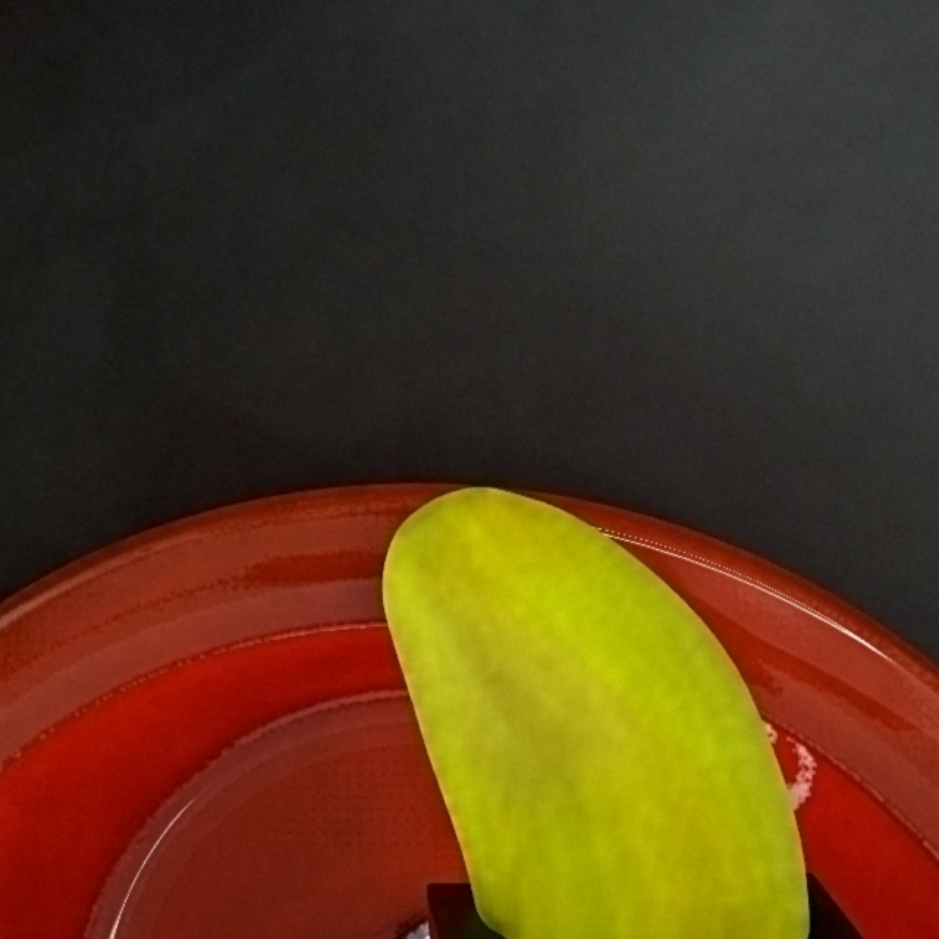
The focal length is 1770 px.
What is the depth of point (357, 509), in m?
0.195
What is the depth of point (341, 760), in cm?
25.2
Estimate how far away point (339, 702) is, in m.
0.249
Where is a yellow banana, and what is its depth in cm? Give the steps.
Position in the image: (558, 828)
Opposite edges: (436, 775), (743, 679)
Size in the image = sqrt((743 - 436)^2 + (775 - 679)^2) = 322 px
True size: about 2.7 cm
Distance = focal length * true size / size in the image = 1770 * 2.7 / 322 = 14.8 cm
